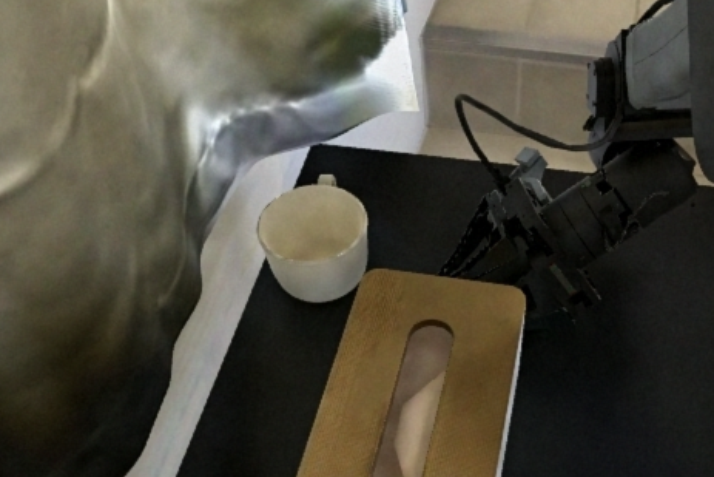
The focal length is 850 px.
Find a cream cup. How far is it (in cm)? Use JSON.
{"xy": [327, 238], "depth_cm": 76.1}
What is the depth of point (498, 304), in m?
0.61
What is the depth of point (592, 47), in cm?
151.7
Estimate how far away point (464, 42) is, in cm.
153.2
